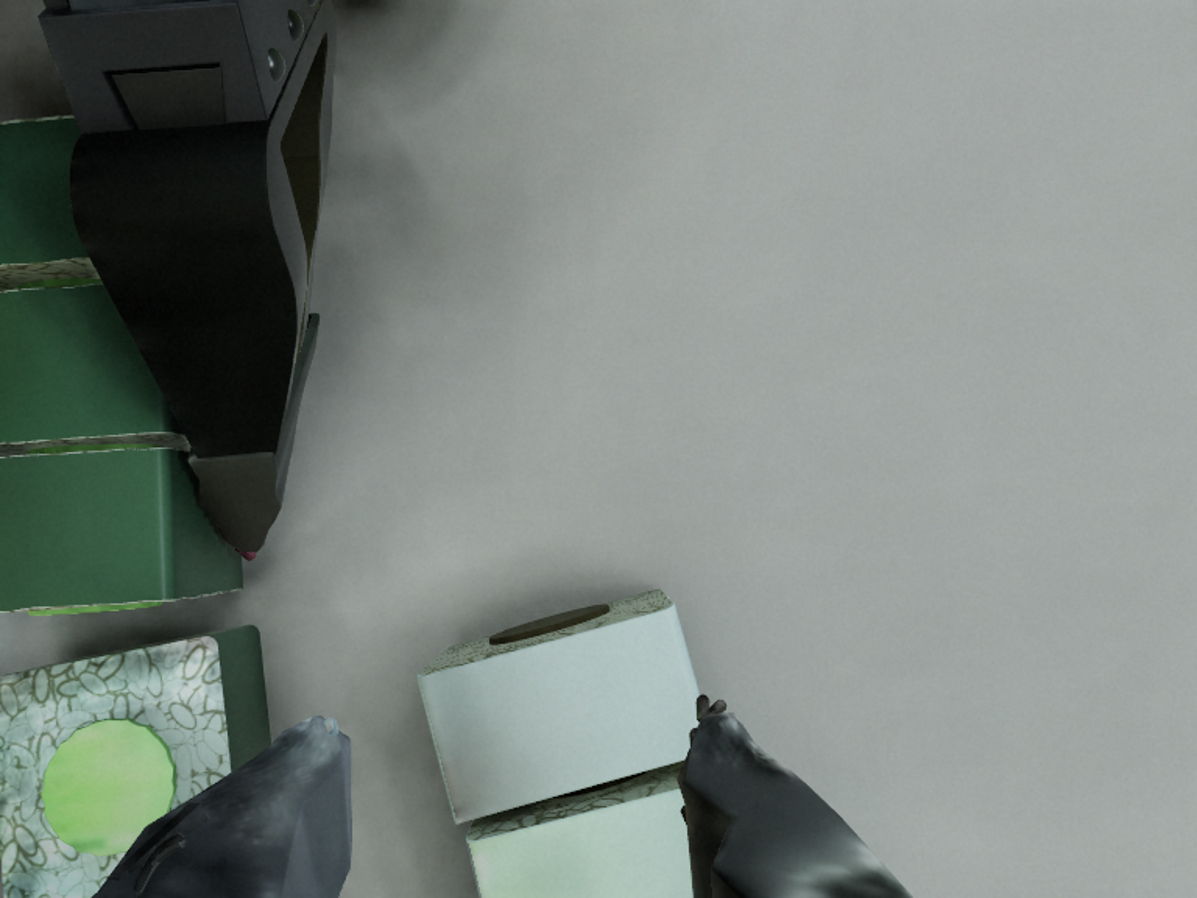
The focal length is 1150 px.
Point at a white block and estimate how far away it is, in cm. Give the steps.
Position in the image: (630, 714)
Edge pixels: (433, 739), (692, 667)
Span in the image = √((692 − 433)² + (739 − 667)²) = 269 px
Real span ≈ 3.6 cm
Distance from the camera = focal length × real span ÷ span in the image = 1150 × 3.6 ÷ 269 = 15.4 cm
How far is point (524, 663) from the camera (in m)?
0.15
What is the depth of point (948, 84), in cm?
19.8
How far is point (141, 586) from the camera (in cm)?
15.5
